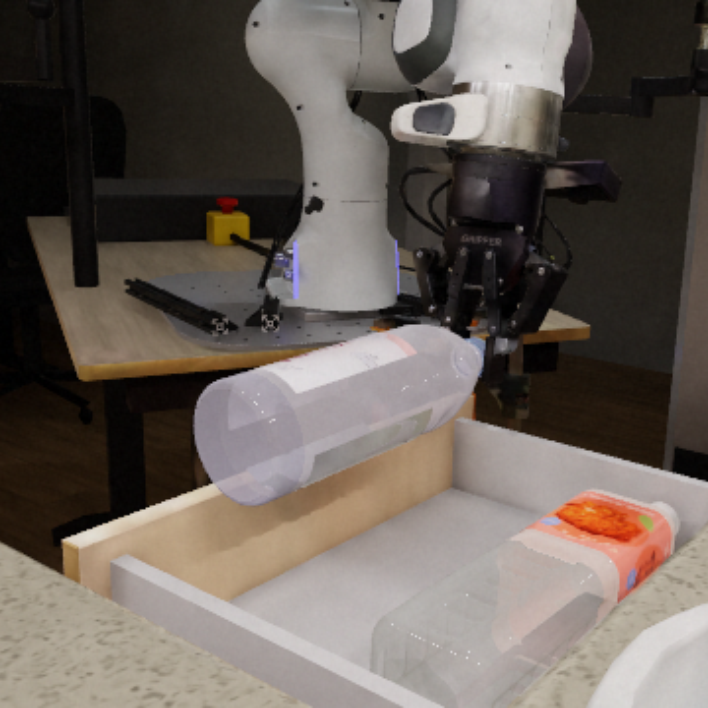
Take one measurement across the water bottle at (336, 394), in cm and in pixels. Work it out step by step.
True size ≈ 8.0 cm
Opposite edges: (321, 348), (359, 463)
Apparent size = √((359 − 321)² + (463 − 348)²) = 121 px
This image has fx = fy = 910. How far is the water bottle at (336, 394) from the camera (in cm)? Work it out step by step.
Depth = focal length × true size / apparent size = 910 × 8.0 / 121 = 60.2 cm
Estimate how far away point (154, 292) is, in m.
1.201
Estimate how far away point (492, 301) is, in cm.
71.2
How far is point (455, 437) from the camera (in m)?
0.846
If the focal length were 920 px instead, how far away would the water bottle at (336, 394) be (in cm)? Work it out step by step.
Depth = focal length × true size / apparent size = 920 × 8.0 / 121 = 60.8 cm
